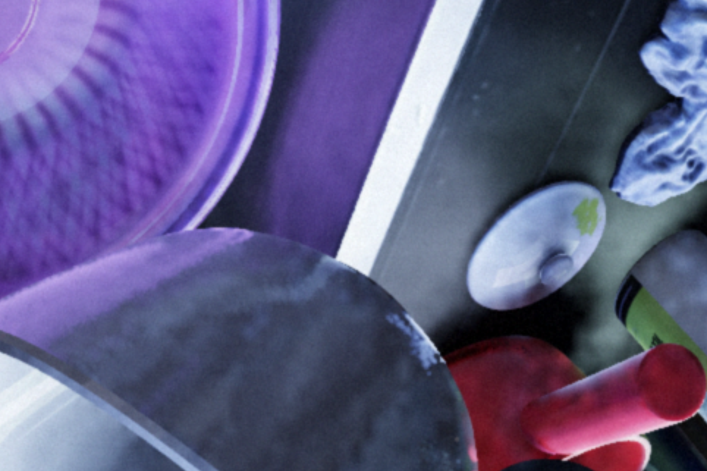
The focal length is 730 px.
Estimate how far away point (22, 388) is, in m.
0.119
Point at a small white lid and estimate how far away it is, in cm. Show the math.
Pixel: (511, 257)
Edge pixels: (478, 303), (593, 188)
Apparent size = √((593 - 478)² + (303 - 188)²) = 163 px
Physical size ≈ 8.9 cm
Depth = focal length × physical size / apparent size = 730 × 8.9 / 163 = 39.9 cm
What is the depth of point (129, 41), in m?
0.410
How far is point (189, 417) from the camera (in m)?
0.071
